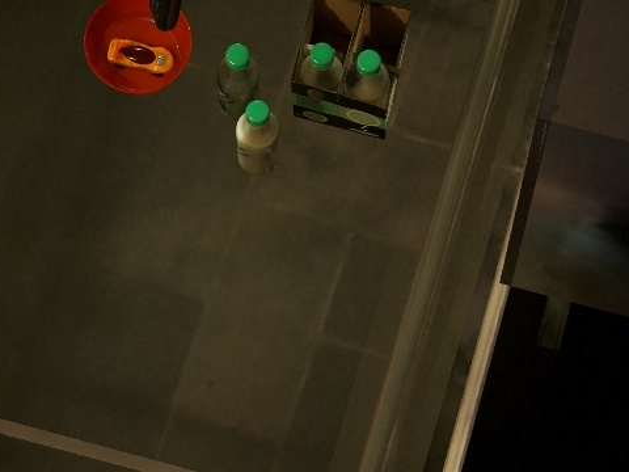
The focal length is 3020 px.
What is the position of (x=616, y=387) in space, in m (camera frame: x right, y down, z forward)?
(0.405, 0.203, 4.044)

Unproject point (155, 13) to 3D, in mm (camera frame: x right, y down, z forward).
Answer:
(-170, -238, 3229)

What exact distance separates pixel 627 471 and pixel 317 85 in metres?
0.989

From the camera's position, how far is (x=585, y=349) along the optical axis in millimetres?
3031

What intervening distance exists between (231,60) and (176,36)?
192 millimetres

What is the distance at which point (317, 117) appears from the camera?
3.340m

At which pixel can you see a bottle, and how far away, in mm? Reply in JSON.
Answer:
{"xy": [247, 91], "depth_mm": 3258}

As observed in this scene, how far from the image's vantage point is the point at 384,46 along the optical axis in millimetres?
3380

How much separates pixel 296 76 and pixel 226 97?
3.20 inches

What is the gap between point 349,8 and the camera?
3307 mm

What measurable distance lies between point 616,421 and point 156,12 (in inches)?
43.47

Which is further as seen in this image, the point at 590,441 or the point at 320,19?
the point at 590,441

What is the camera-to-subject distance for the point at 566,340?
303.4 cm

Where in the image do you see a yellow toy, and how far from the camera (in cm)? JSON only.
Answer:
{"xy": [144, 55], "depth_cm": 335.2}

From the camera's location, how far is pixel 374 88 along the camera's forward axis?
3246 millimetres

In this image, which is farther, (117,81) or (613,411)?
(613,411)

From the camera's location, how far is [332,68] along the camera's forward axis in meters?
3.240

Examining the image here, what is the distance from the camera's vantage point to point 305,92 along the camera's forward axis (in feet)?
10.733
